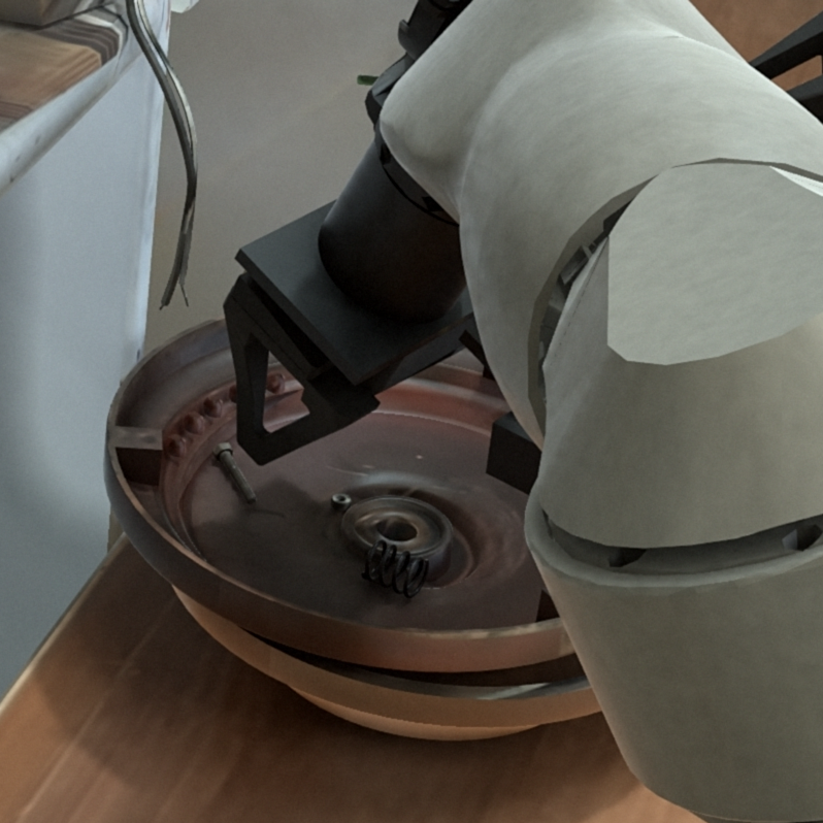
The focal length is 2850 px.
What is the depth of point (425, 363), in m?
1.06
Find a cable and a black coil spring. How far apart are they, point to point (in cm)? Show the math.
Cable: pixel (167, 295), depth: about 108.5 cm
Black coil spring: pixel (407, 587), depth: about 108.6 cm
Gap across the image: about 14.4 cm
Depth gap = 108.6 - 108.5 = 0.1 cm
Distance = sqrt(gap across the image^2 + depth gap^2) = sqrt(14.4^2 + 0.1^2) = 14.4 cm
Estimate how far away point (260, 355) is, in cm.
106.9
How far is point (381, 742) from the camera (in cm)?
108.6
